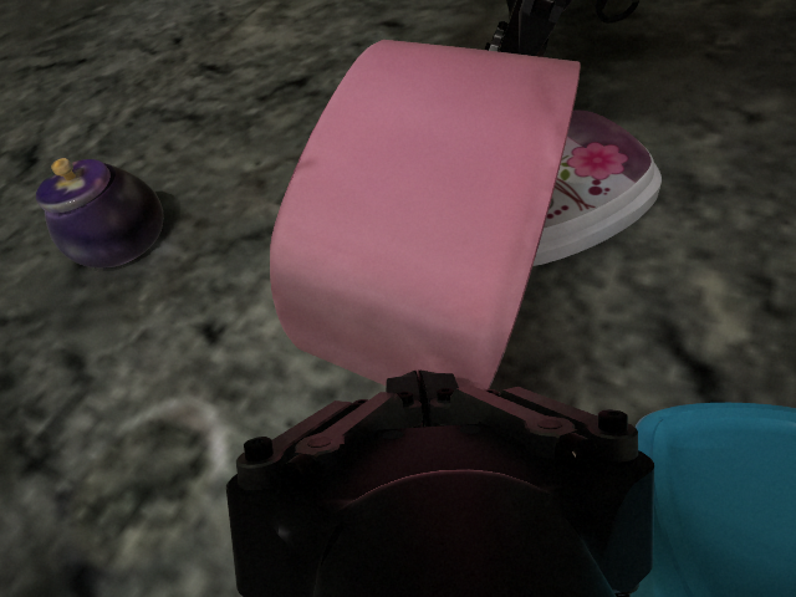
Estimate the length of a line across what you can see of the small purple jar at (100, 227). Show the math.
True size: about 9.1 cm
Edges: (65, 256), (150, 187)
Size in pixels = sqrt((150 - 65)^2 + (256 - 187)^2) = 109 px
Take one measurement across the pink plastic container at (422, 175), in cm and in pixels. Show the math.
True size: about 15.5 cm
Edges: (367, 378), (458, 47)
Size in pixels = sqrt((458 - 367)^2 + (378 - 47)^2) = 343 px
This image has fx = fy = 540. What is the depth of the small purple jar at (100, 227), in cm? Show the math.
Depth = focal length * true size / size in pixels = 540 * 9.1 / 109 = 45.1 cm
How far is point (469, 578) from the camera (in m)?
0.063
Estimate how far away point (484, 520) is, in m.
0.075
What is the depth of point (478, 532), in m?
0.072
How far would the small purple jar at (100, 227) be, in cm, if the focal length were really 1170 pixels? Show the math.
Depth = focal length * true size / size in pixels = 1170 * 9.1 / 109 = 97.7 cm
